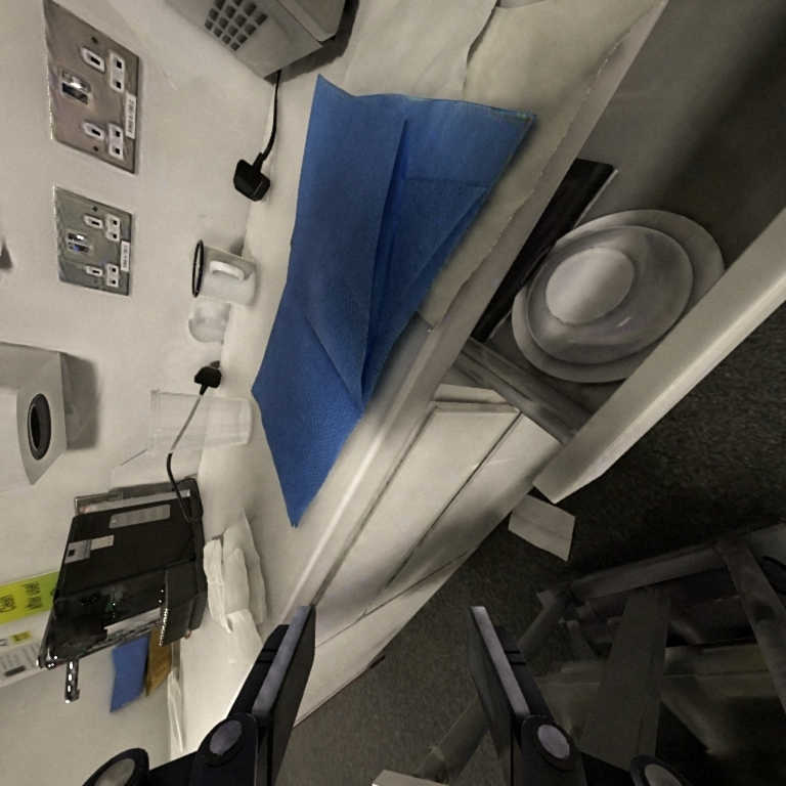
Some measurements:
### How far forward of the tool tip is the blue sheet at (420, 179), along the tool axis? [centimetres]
6.7

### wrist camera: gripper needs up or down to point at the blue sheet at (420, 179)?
up

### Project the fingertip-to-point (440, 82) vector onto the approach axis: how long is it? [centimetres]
5.6

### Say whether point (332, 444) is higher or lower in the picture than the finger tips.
Higher

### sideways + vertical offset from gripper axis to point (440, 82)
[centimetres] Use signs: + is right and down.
[3.0, -28.5]

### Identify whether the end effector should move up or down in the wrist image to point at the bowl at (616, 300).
up

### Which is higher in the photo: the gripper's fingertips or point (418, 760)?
The gripper's fingertips

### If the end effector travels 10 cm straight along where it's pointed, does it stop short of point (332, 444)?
Yes

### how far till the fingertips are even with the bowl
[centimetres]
11.7

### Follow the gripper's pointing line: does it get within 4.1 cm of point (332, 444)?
No

